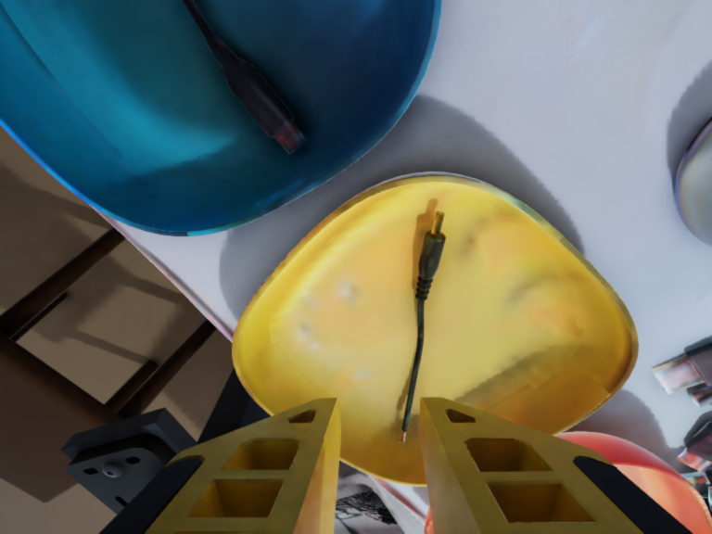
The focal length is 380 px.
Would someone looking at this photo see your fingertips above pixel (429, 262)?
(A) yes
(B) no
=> B
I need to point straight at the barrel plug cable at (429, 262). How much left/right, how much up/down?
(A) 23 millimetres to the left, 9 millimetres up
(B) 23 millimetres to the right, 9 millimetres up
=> B
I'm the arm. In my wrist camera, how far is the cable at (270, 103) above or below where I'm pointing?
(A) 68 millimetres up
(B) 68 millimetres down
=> A
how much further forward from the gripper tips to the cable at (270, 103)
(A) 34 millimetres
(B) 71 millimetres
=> B
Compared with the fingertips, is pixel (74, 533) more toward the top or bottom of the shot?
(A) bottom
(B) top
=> A
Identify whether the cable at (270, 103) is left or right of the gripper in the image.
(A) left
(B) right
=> A
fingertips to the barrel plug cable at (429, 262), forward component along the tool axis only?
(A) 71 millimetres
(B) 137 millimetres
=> A
